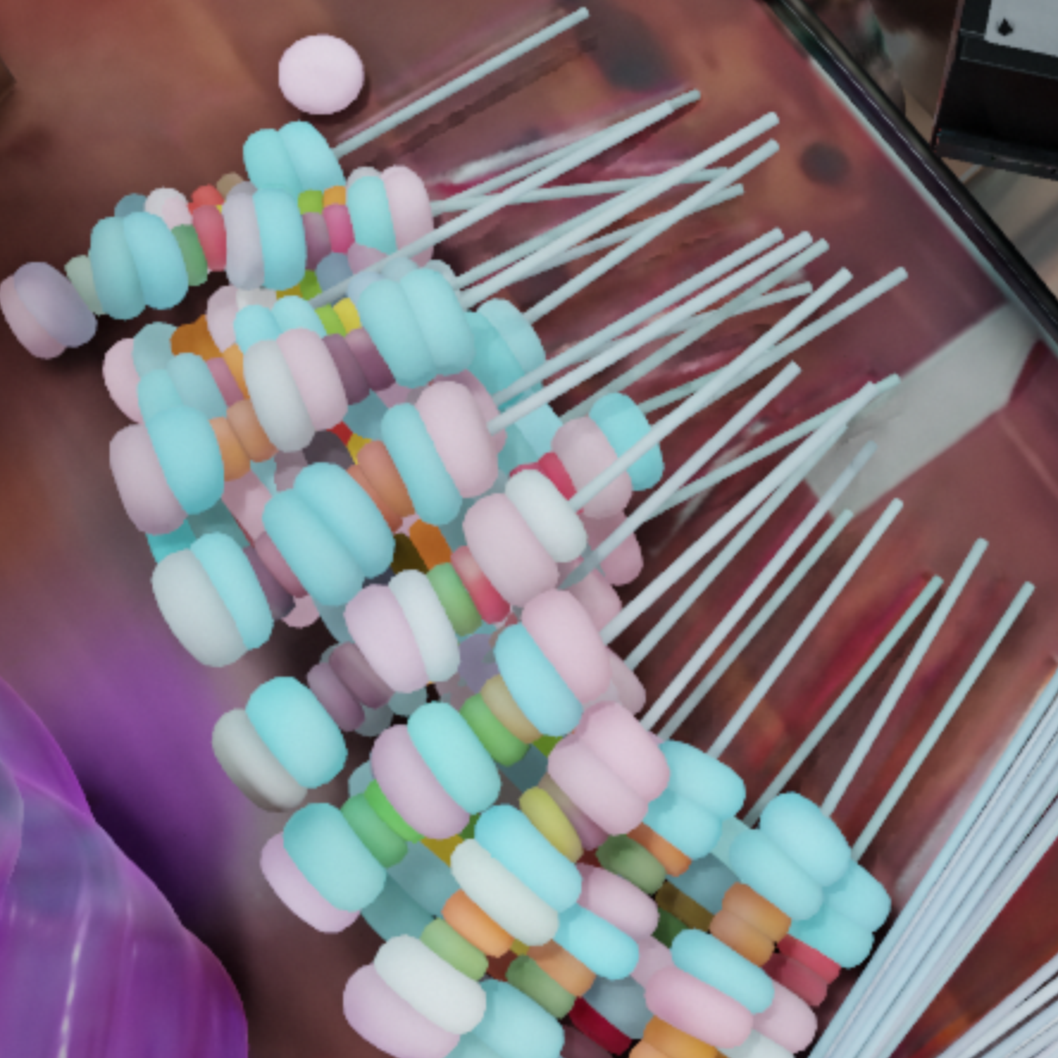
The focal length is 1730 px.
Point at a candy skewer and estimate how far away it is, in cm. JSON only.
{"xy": [260, 739], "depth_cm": 38.9}
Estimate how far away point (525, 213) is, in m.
0.512
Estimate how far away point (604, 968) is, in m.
0.406
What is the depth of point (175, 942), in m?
0.361
